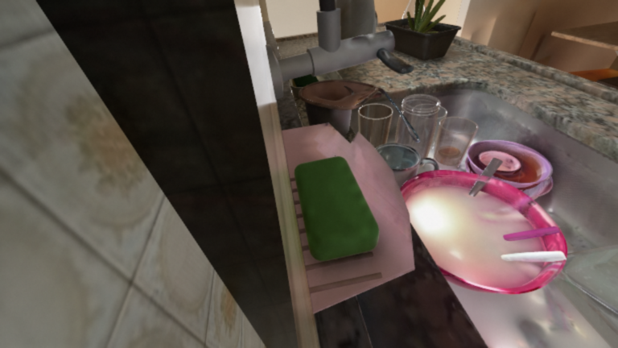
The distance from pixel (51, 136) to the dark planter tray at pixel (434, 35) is 27.6 inches.
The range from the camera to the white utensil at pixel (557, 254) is 11.2 inches.
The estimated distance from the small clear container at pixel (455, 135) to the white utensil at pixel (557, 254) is 9.3 inches.
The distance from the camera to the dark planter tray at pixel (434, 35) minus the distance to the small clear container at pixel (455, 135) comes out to 5.3 inches.
